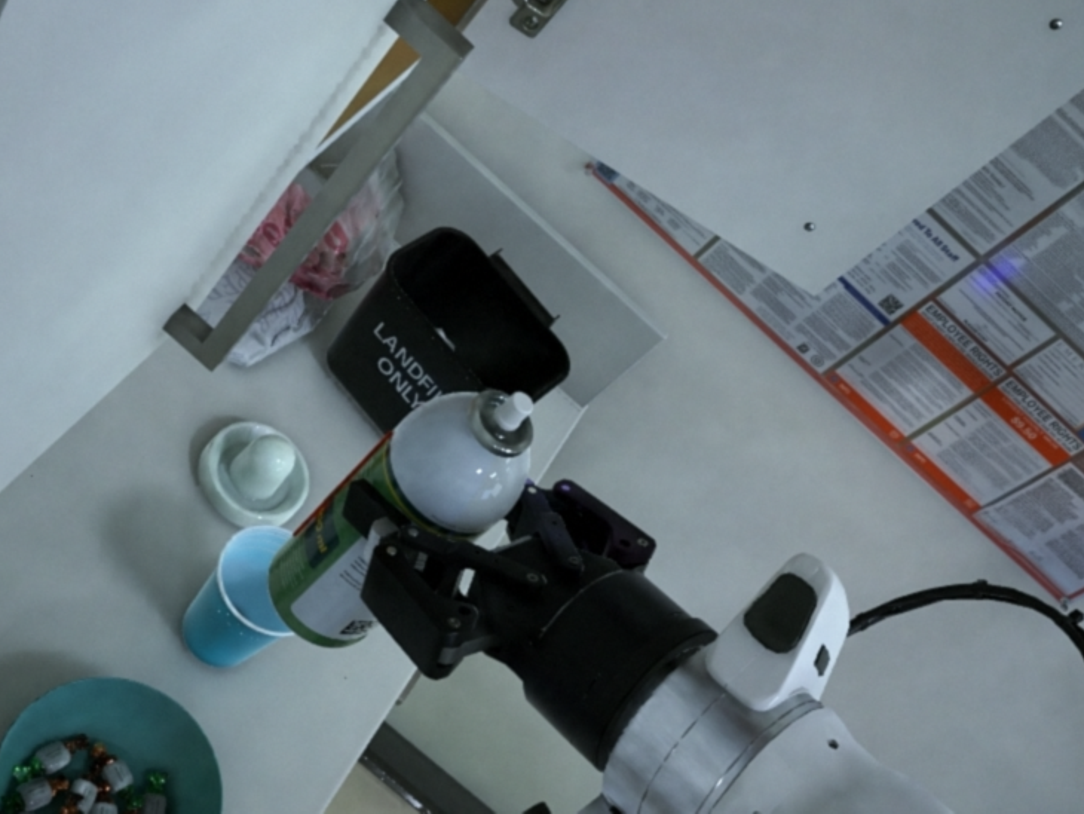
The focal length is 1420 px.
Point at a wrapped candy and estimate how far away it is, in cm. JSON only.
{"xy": [27, 793], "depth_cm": 103.4}
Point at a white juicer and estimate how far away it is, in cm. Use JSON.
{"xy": [248, 479], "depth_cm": 126.1}
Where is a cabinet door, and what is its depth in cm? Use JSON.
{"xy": [0, 230], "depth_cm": 30.8}
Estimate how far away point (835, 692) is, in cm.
170.1
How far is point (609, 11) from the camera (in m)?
0.93
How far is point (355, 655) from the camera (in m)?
1.27
